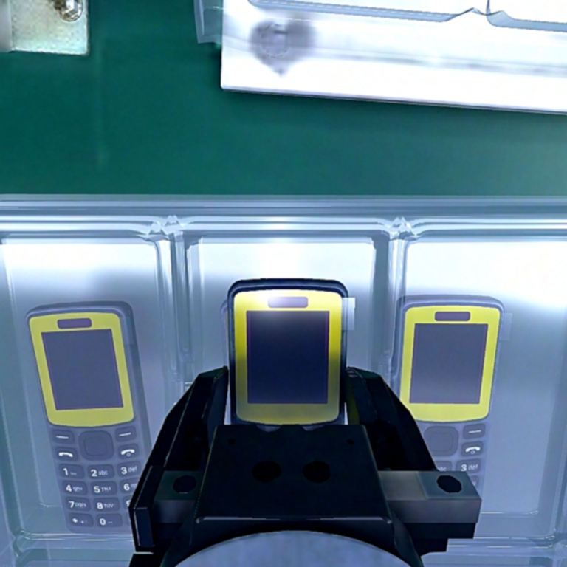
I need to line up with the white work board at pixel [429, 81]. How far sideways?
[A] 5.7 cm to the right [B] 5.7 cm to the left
A
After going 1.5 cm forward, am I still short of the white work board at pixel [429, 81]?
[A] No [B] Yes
B
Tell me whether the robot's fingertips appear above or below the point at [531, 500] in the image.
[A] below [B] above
B
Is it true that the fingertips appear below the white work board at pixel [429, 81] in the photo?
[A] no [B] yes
B
